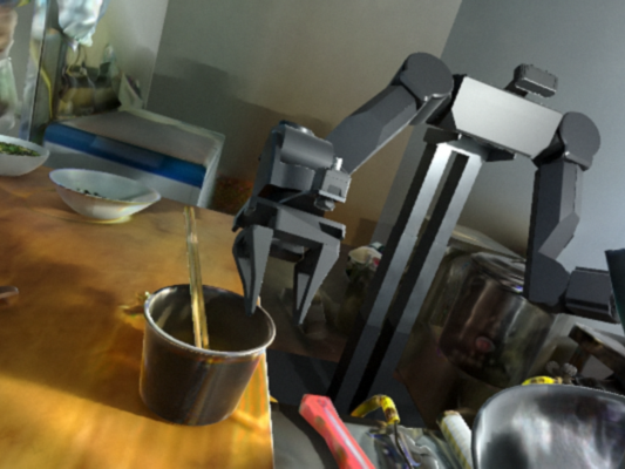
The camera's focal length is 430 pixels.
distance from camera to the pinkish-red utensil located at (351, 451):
48.2 cm
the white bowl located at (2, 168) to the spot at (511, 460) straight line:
90.7 cm
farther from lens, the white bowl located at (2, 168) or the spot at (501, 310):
The spot at (501, 310)
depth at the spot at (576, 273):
86.9 cm
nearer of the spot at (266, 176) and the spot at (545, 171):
The spot at (266, 176)
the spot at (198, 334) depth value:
41.7 cm
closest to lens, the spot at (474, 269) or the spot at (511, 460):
The spot at (511, 460)
